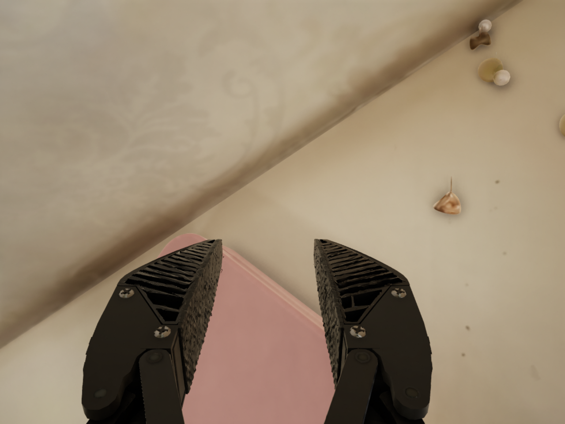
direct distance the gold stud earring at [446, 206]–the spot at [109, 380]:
21.7 centimetres.
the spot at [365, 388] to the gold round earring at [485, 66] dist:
25.4 centimetres.
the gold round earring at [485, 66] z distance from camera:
29.4 centimetres.
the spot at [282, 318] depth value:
24.4 centimetres.
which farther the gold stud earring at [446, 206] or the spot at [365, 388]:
The gold stud earring at [446, 206].
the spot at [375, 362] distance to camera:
11.9 centimetres.
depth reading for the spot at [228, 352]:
25.2 centimetres.
